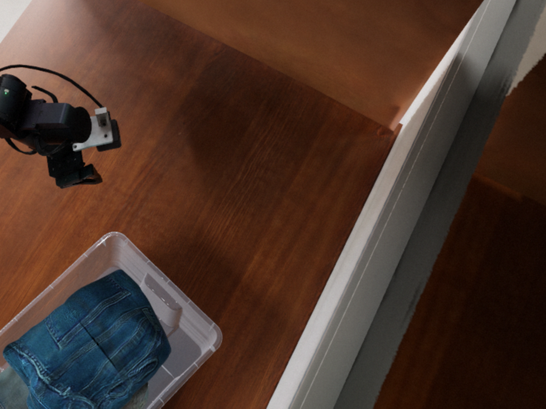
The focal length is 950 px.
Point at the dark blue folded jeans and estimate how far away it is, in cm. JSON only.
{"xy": [95, 361], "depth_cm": 159.0}
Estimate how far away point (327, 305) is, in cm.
156.4
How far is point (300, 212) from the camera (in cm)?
186.2
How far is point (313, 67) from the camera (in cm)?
191.4
